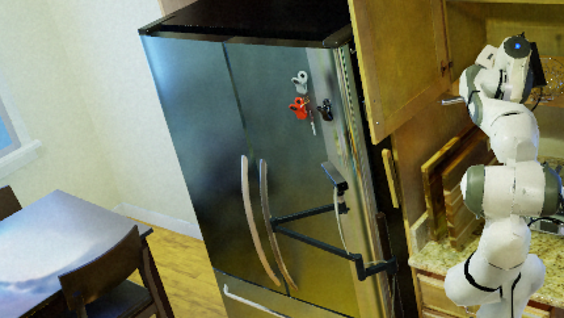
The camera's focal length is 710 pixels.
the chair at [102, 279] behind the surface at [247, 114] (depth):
0.69 meters
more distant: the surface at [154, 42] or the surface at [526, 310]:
The surface at [154, 42]
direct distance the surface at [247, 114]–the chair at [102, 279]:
1.16 meters
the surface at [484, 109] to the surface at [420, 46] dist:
0.61 meters
